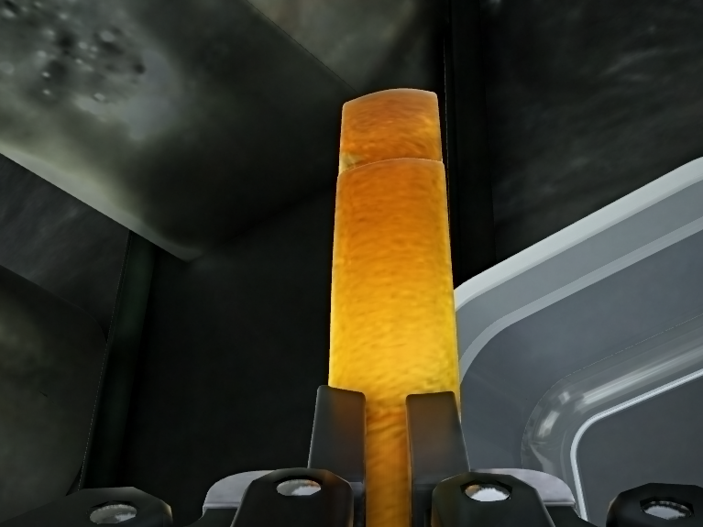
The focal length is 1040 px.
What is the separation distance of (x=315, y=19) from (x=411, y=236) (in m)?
0.261

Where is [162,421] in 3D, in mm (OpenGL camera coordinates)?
(-87, -73, -483)

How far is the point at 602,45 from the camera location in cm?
41.9

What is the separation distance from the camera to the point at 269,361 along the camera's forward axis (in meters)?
0.449

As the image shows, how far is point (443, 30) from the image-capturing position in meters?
0.449

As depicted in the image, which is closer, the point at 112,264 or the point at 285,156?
the point at 285,156

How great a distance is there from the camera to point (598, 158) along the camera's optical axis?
0.390 metres

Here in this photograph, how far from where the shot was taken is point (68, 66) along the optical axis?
42.6cm

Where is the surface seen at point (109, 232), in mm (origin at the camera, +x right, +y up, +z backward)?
(-149, 19, -645)

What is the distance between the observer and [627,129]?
38.7 centimetres

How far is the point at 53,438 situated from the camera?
0.522m

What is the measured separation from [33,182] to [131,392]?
1.032ft

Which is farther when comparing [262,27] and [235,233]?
[235,233]

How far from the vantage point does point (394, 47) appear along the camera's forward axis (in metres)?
0.438

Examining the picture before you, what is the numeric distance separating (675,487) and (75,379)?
46.4 cm

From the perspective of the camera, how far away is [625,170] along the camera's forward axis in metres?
0.377

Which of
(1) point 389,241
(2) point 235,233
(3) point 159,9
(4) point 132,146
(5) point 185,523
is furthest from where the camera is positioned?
(2) point 235,233

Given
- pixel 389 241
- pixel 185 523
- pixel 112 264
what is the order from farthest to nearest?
pixel 112 264
pixel 185 523
pixel 389 241

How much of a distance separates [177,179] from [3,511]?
0.187 metres

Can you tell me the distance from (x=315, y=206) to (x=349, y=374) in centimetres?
33.1

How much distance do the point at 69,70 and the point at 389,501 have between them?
33.4 cm

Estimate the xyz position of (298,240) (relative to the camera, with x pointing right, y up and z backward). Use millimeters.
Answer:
(-24, 11, -478)

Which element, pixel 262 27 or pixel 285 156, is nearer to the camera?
pixel 262 27
